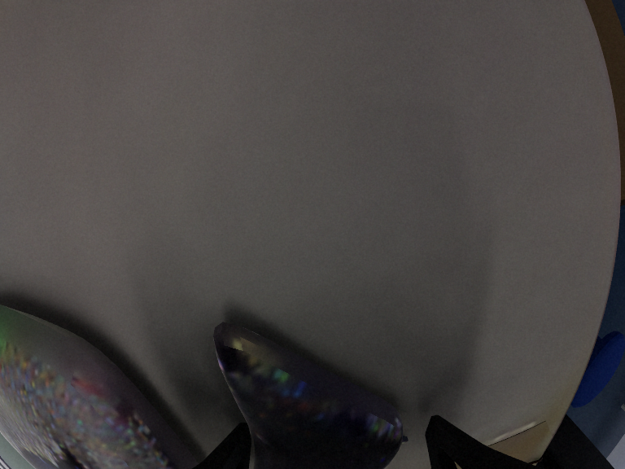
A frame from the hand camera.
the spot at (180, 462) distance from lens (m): 0.089
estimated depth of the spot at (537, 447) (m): 0.129
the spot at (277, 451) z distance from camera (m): 0.075
